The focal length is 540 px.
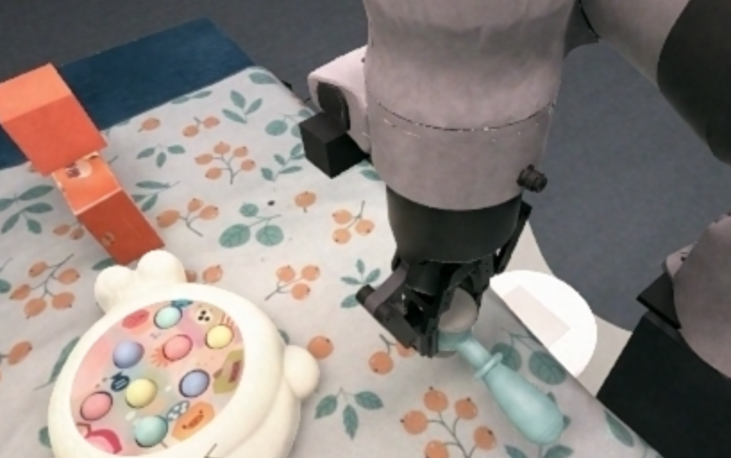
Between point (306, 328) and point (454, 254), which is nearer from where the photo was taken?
point (454, 254)

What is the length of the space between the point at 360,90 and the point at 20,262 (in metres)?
0.523

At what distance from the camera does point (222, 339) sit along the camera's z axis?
18.27 inches

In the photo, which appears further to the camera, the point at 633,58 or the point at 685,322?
the point at 685,322

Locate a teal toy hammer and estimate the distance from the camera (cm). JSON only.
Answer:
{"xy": [542, 410], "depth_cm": 34.9}

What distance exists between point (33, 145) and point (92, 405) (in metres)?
0.270

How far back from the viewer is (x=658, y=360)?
1.675ft

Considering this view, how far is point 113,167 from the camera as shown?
2.314ft

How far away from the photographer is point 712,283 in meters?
0.442

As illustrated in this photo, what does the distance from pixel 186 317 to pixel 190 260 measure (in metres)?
0.119

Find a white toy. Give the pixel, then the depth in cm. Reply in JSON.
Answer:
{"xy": [204, 407], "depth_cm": 43.0}

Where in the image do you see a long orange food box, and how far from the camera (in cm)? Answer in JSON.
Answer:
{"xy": [93, 195], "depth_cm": 54.8}

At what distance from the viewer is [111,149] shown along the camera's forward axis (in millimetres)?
729

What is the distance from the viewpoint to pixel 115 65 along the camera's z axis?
86.8 cm

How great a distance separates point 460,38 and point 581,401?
37.0cm

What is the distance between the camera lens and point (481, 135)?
21.5 centimetres

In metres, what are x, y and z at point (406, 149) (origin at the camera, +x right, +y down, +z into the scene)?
(0.018, -0.034, 0.232)

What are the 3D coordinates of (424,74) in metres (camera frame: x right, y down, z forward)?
(0.023, -0.059, 0.205)

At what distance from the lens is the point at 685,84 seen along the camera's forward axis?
163 mm

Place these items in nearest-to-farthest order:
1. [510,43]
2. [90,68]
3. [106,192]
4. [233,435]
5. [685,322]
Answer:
[510,43]
[233,435]
[685,322]
[106,192]
[90,68]
